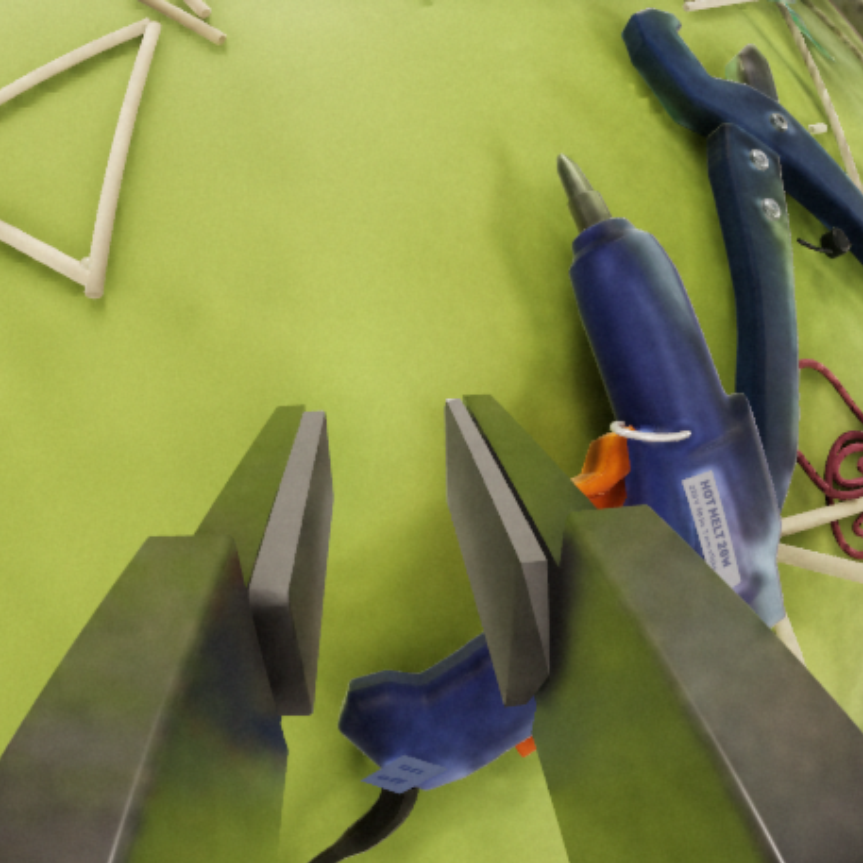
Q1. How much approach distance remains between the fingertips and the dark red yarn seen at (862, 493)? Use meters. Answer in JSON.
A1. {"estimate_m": 0.039}

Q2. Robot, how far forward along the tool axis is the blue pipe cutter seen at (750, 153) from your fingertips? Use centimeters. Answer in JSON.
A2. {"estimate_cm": 7.8}

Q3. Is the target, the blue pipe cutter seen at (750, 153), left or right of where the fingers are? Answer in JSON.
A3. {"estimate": "right"}

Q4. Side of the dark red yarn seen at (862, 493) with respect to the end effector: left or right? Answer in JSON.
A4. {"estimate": "right"}

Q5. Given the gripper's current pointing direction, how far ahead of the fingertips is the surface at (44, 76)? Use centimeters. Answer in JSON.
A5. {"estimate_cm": 8.5}

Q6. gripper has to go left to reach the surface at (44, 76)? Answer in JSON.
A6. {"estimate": true}

